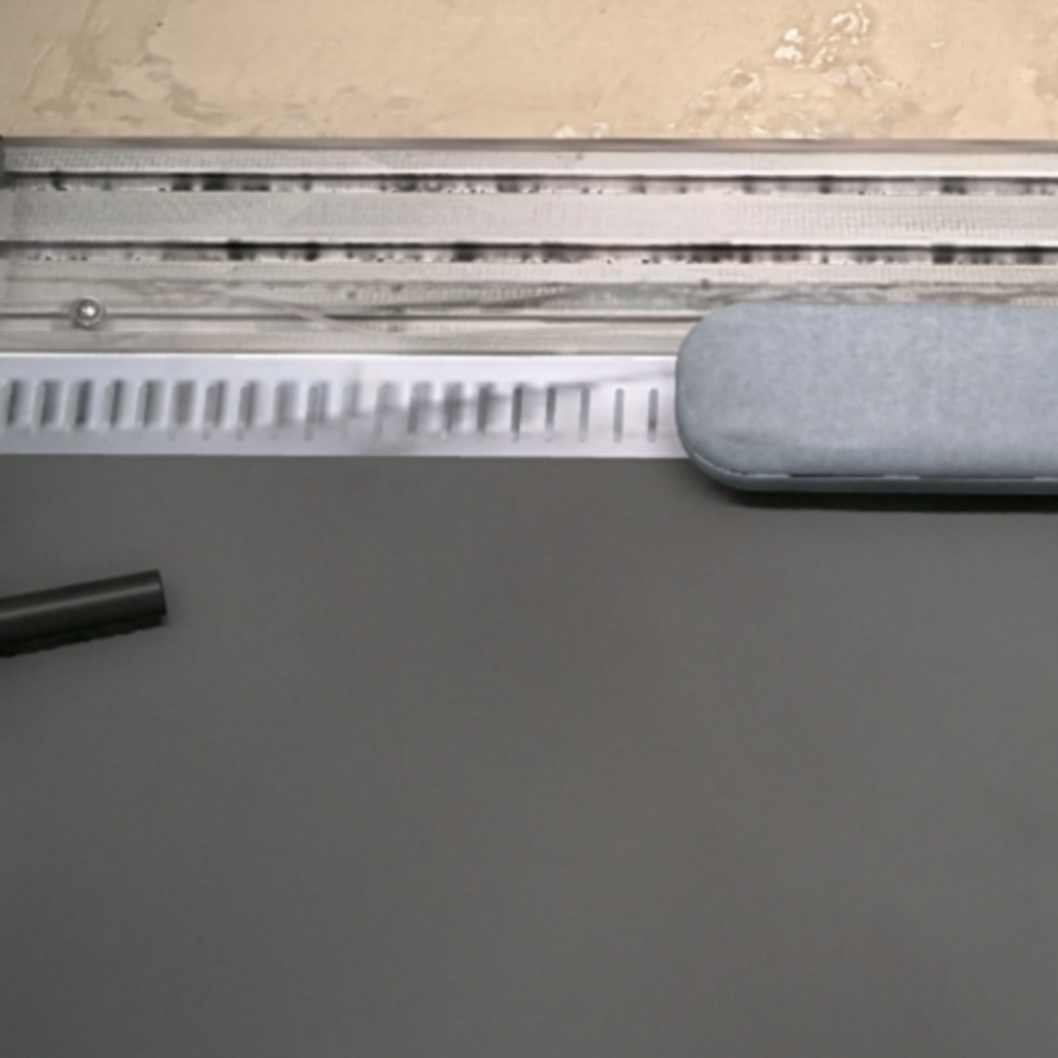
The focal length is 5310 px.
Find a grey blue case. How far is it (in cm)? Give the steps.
Pixel: (1030, 416)
Endpoints: (924, 492), (926, 302)
Apparent size = sqrt((926 - 924)^2 + (492 - 302)^2) = 190 px
Physical size ≈ 6.4 cm
Distance = focal length * physical size / apparent size = 5310 * 6.4 / 190 = 178.9 cm
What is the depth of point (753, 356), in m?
1.70
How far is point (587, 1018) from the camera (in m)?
1.59
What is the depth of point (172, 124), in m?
1.81
